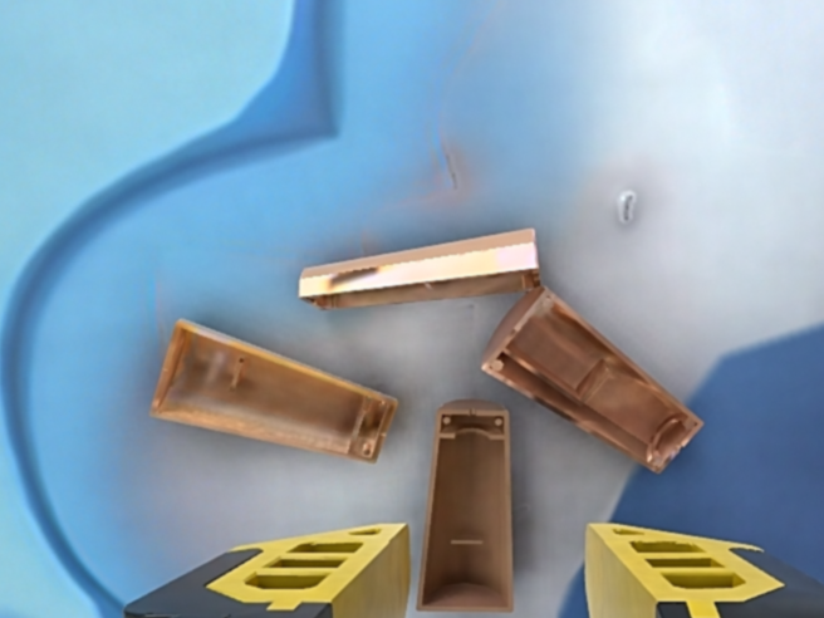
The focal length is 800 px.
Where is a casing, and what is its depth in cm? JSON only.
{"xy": [461, 580], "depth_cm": 18.8}
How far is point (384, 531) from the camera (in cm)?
14.9
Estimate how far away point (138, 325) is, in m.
0.172
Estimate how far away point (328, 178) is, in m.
0.166
